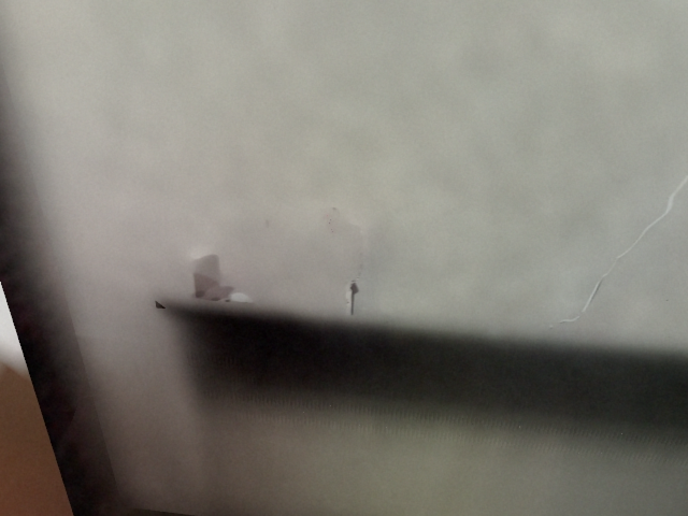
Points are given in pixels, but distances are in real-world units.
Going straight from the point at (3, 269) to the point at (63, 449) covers 479 mm.
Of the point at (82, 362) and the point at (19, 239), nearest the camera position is the point at (19, 239).
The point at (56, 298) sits 898 mm from the camera.
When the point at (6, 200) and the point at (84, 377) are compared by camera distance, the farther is the point at (84, 377).
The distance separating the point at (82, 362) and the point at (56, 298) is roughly 197 mm.
